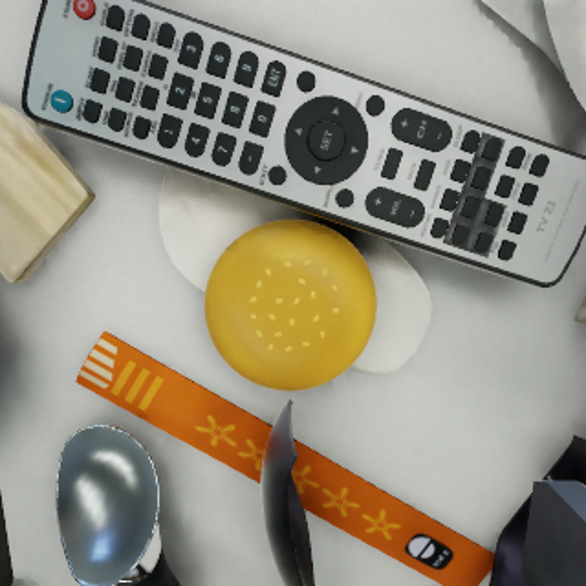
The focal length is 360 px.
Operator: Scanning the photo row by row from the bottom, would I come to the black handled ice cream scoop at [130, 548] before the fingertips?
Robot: yes
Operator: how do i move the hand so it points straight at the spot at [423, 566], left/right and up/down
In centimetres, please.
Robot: 7.1 centimetres to the right, 11.8 centimetres down
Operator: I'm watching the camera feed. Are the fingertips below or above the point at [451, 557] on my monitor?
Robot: above
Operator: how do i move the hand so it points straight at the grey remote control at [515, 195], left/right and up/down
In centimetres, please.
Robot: 8.5 centimetres to the right, 6.0 centimetres up
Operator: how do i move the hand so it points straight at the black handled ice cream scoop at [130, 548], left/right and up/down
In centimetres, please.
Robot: 6.3 centimetres to the left, 8.6 centimetres down
